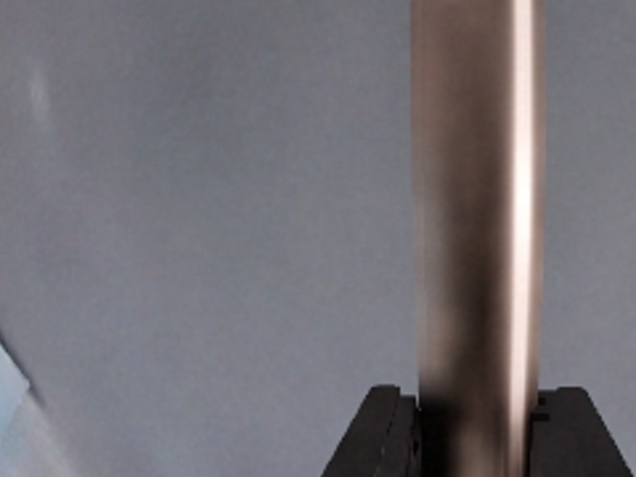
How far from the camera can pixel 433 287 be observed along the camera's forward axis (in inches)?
2.16

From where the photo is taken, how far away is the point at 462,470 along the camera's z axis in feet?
0.183

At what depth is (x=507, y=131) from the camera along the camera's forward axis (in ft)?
0.162

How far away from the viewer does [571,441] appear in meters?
0.048

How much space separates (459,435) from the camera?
55 mm

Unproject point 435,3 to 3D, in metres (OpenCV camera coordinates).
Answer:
(0.010, -0.022, 0.050)

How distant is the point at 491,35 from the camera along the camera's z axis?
4.8 centimetres

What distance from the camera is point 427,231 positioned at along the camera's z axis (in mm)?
54

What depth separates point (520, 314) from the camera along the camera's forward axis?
0.053 m

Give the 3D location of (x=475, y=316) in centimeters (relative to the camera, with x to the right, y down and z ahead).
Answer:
(1.5, 0.7, 5.2)

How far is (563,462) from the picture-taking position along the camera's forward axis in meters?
0.045

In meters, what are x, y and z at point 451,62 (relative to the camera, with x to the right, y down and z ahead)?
(0.012, -0.017, 0.050)
